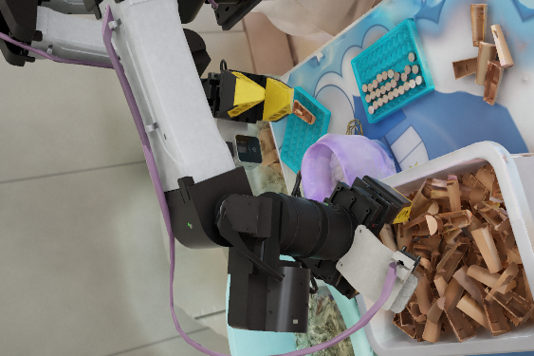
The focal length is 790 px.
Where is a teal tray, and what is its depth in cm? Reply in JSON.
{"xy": [401, 46], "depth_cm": 100.6}
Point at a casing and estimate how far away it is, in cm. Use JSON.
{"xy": [470, 68], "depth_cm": 91.7}
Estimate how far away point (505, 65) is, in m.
0.86
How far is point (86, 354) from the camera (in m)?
1.68
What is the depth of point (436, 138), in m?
0.98
